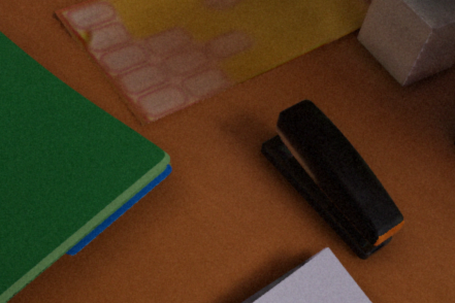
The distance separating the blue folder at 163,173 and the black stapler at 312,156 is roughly eleven centimetres.
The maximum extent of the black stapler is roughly twelve centimetres.
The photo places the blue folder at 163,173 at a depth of forty-four centimetres.
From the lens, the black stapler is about forty-five centimetres away.
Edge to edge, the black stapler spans six centimetres.
